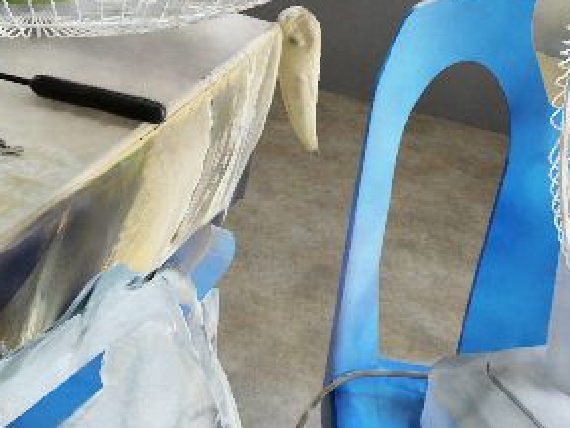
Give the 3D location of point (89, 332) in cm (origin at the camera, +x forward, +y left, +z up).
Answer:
(37.5, 7.5, -4.5)

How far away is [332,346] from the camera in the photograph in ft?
3.221

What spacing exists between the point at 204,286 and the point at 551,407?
53.1 cm

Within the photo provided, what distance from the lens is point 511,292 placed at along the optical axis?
3.411 ft

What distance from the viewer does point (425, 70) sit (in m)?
0.985

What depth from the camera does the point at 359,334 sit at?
987 millimetres

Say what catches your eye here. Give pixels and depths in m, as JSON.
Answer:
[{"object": "crumpled pale cloth", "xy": [141, 334], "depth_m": 0.343}, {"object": "white fan stand", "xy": [547, 425], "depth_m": 0.825}]

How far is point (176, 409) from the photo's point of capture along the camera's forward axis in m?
0.327

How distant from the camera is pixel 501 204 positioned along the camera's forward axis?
40.32 inches

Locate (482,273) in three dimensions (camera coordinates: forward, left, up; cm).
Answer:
(103.3, -20.2, -6.2)

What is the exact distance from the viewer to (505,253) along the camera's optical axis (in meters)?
1.033

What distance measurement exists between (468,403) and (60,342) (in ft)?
1.850

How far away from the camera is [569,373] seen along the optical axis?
2.818ft

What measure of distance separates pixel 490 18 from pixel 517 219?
200 millimetres
